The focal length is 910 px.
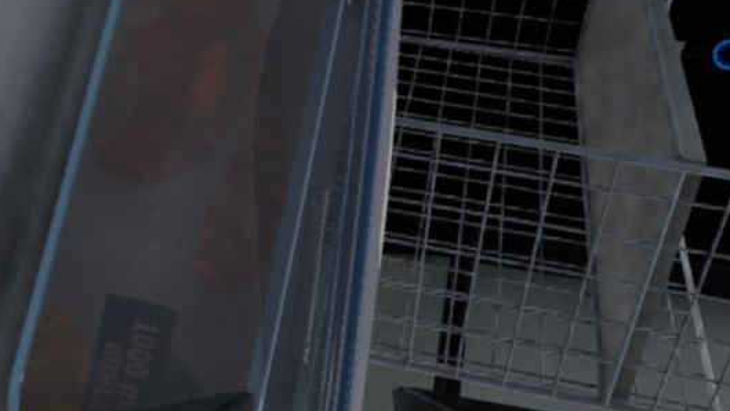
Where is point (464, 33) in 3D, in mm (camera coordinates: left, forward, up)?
(-199, 1843, 346)

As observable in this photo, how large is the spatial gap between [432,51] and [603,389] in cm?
145.5

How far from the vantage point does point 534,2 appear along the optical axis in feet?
5.642

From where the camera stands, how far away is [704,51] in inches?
64.94

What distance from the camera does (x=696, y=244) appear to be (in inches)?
65.43

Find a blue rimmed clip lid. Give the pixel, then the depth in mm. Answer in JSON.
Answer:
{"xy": [338, 175], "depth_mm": 204}

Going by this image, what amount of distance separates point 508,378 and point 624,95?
194 millimetres

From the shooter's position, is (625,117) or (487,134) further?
(625,117)

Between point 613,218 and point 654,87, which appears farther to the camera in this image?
point 613,218

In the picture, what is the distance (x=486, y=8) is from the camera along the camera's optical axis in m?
1.762

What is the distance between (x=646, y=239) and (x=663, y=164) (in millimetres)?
63

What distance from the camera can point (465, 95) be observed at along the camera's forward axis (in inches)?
71.18

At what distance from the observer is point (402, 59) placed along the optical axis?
72.24 inches

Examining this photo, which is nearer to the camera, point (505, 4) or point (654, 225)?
point (654, 225)

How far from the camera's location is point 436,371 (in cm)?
48.4

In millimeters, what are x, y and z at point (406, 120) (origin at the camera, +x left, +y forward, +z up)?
(-18, 398, 37)

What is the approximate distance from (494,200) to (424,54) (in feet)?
1.207

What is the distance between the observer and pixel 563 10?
1727 mm
